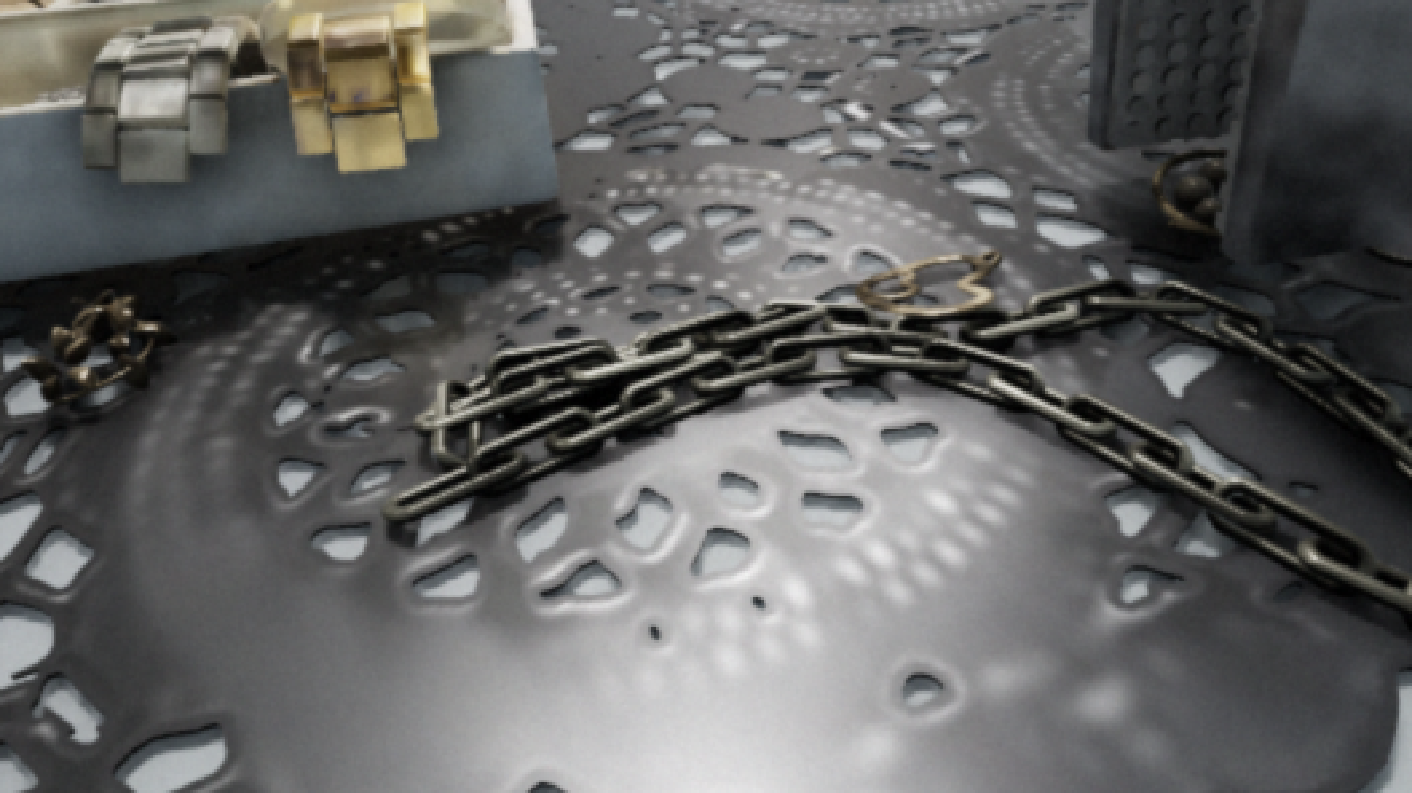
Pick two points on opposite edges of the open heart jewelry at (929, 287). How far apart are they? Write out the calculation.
Real span ≈ 1.6 cm
Opposite edges: (855, 295), (977, 282)
Span in the image = sqrt((977 - 855)^2 + (295 - 282)^2) = 123 px
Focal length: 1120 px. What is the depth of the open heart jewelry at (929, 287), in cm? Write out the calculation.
Distance = focal length * real span / span in the image = 1120 * 1.6 / 123 = 14.6 cm
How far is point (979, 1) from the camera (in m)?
0.262
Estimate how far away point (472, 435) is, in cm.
12.8
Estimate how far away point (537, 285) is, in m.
0.159
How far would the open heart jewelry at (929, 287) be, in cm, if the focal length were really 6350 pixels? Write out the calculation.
Distance = focal length * real span / span in the image = 6350 * 1.6 / 123 = 82.6 cm
